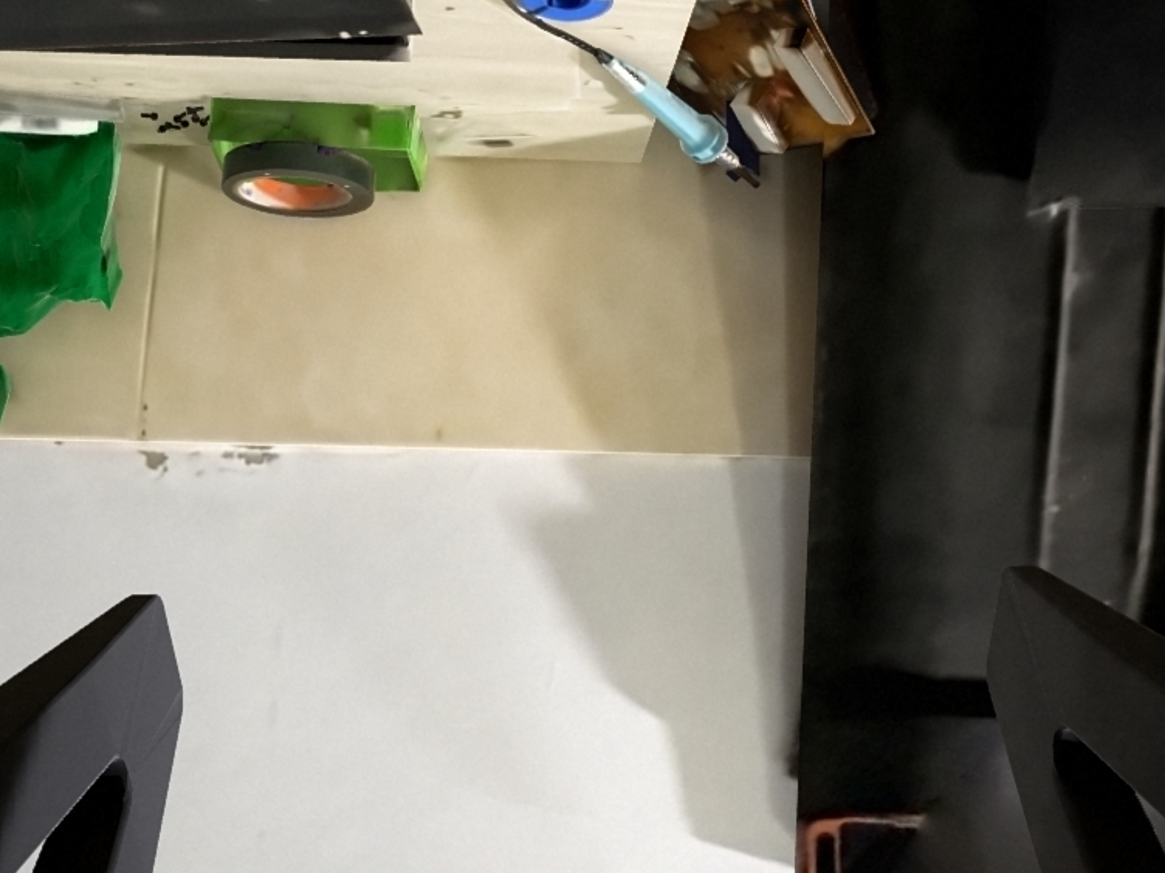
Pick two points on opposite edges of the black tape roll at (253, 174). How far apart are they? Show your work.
True span ≈ 10.4 cm
Edges: (221, 179), (374, 179)
Span in pixels = 374 - 221 = 153 px
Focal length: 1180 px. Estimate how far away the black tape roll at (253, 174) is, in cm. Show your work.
Distance from the camera = focal length · true span / span in pixels = 1180 · 10.4 / 153 = 80.2 cm
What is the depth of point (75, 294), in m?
0.835
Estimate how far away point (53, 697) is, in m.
0.088
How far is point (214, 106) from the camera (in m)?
0.798
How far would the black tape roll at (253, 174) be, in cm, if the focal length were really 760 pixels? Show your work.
Distance from the camera = focal length · true span / span in pixels = 760 · 10.4 / 153 = 51.7 cm
